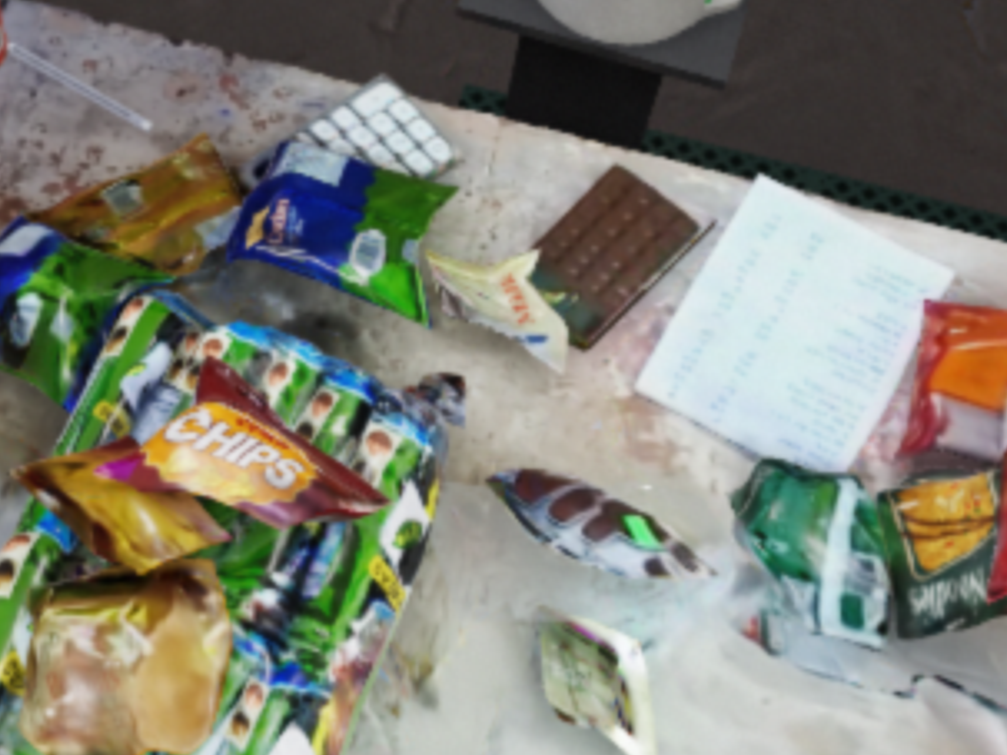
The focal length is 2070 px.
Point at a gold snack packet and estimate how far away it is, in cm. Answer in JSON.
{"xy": [101, 706], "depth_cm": 116.4}
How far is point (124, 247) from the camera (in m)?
1.414
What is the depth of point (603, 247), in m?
1.462
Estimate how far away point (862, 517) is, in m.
1.342
